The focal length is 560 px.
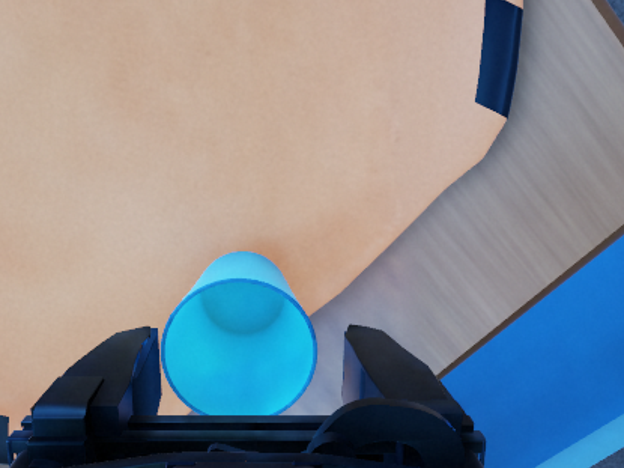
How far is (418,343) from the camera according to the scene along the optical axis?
21.4 centimetres

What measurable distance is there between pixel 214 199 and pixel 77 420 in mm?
100

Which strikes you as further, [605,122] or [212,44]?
[605,122]

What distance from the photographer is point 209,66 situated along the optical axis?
0.18m

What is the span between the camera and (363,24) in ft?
0.61

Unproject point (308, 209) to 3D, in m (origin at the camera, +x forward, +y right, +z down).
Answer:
(0.197, -0.001, -0.008)

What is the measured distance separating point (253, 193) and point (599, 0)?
0.430ft

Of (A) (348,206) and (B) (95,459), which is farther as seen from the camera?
(A) (348,206)

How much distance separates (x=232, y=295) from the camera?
0.651 ft

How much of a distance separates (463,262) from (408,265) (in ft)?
0.07

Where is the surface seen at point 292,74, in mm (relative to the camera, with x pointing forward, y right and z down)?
(187, -7, -53)

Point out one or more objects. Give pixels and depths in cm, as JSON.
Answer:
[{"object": "blue cup", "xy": [223, 348], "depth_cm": 18.8}]

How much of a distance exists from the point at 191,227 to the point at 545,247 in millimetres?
127

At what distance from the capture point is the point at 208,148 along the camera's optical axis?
189 mm

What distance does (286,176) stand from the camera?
0.19m

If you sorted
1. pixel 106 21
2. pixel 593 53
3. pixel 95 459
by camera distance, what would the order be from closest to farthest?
pixel 95 459
pixel 106 21
pixel 593 53

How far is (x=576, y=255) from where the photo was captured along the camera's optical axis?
213 millimetres

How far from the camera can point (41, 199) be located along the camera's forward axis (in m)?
0.19
